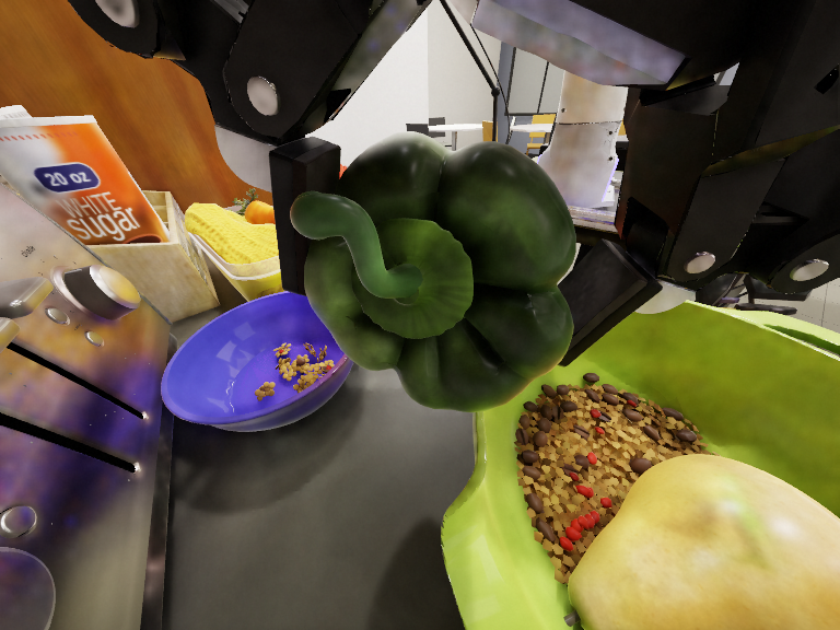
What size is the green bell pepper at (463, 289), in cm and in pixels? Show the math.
Physical span ≈ 6.7 cm
Edges: (366, 149), (529, 384)
Span in pixels = √((529 - 366)² + (384 - 149)²) = 286 px
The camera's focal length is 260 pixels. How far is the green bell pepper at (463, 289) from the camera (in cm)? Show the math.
Depth = focal length · physical span / span in pixels = 260 · 6.7 / 286 = 6.1 cm
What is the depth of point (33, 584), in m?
0.064
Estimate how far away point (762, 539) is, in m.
0.087
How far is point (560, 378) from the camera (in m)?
0.189
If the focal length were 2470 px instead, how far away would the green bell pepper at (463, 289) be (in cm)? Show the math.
Depth = focal length · physical span / span in pixels = 2470 · 6.7 / 286 = 57.9 cm
